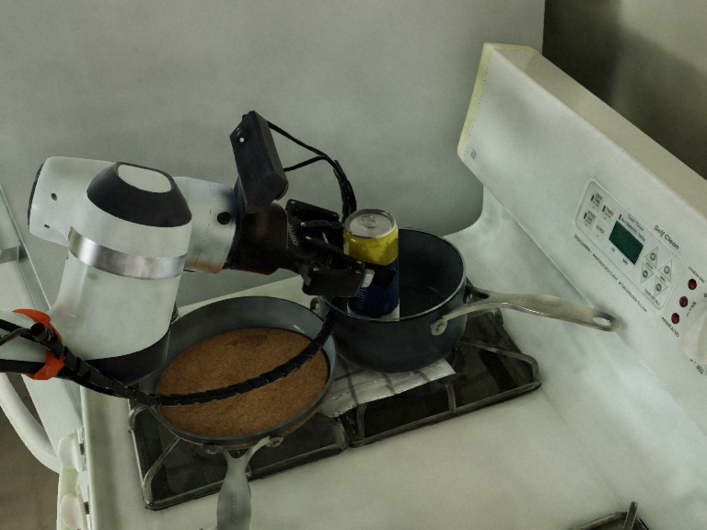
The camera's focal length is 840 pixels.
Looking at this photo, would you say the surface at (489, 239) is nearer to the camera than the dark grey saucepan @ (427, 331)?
no
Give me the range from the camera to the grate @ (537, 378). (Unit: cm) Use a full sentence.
From where the picture was taken, the grate @ (537, 378) is about 91.2 cm away.
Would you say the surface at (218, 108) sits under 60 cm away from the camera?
no
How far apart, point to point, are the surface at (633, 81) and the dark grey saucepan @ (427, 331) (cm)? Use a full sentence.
Going straight from the surface at (633, 81) to the dark grey saucepan @ (427, 331) covers 47.8 cm.
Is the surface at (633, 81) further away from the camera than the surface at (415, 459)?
yes
